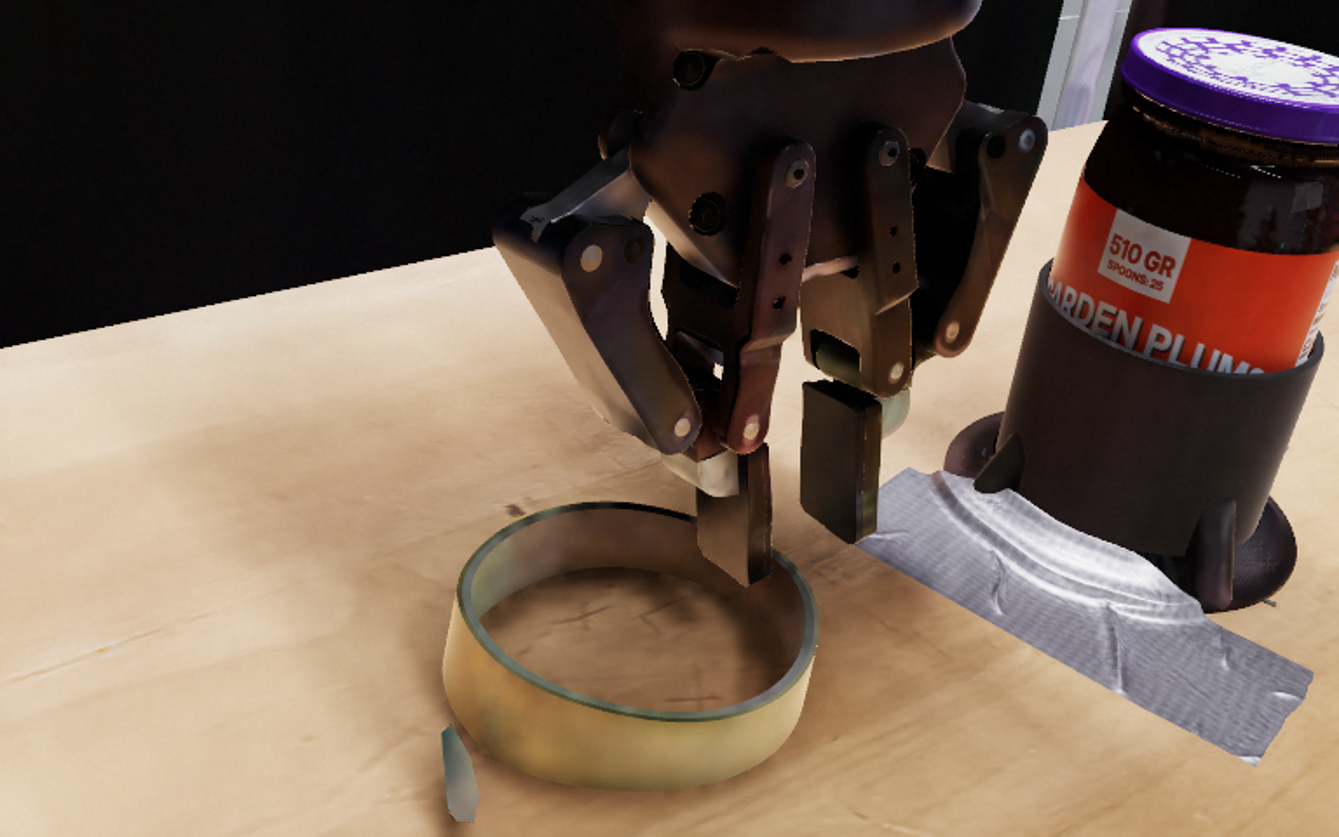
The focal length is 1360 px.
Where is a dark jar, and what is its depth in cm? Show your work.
Position in the image: (1209, 286)
Opposite edges: (1168, 362), (1237, 130)
Apparent size = sqrt((1237 - 1168)**2 + (362 - 130)**2) = 242 px
Physical size ~ 6.1 cm
Distance from the camera = focal length * physical size / apparent size = 1360 * 6.1 / 242 = 34.3 cm
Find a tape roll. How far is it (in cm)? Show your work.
Position in the image: (562, 721)
Opposite edges: (451, 613), (807, 684)
Apparent size = sqrt((807 - 451)**2 + (684 - 613)**2) = 363 px
Physical size ~ 7.8 cm
Distance from the camera = focal length * physical size / apparent size = 1360 * 7.8 / 363 = 29.2 cm
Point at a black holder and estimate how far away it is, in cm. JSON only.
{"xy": [1017, 530], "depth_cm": 38.7}
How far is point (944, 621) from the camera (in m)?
0.357
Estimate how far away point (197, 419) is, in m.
0.396
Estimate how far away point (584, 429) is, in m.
0.417
